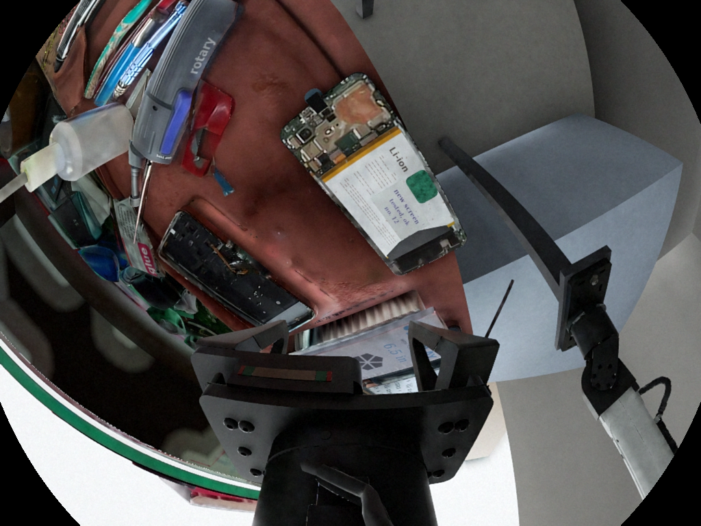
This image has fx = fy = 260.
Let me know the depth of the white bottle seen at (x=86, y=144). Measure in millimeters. 102 mm.
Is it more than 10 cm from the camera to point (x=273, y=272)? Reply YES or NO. YES.
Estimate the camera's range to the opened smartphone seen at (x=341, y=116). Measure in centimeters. 14.9 cm.
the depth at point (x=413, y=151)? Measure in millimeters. 159 mm.
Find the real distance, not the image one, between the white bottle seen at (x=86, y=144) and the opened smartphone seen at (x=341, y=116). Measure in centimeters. 18.9 cm.
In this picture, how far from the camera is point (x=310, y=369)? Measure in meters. 0.085 m.
